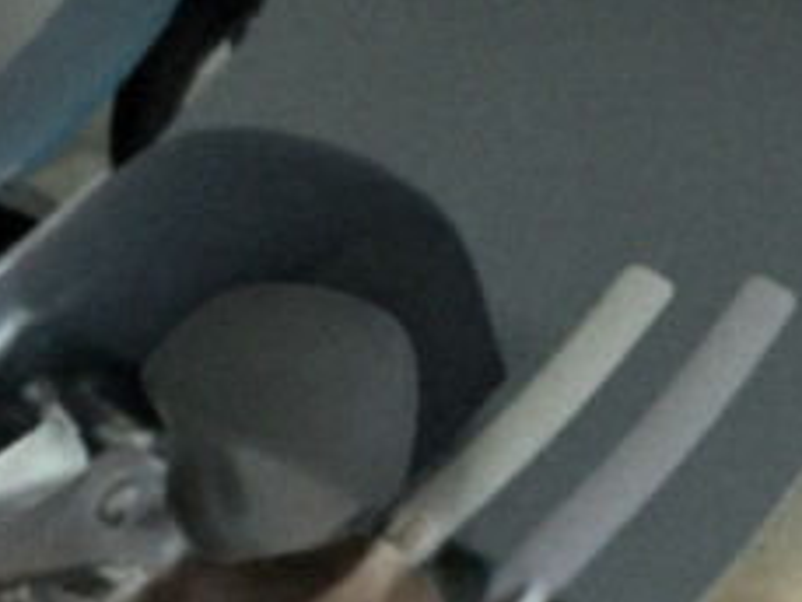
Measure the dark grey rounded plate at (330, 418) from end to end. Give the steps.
True span ≈ 6.8 cm
Edge pixels: (263, 284), (308, 549)
Span in pixels = √((308 − 263)² + (549 − 284)²) = 269 px
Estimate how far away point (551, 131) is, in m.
0.253
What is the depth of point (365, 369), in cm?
16.5
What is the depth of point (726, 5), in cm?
20.3
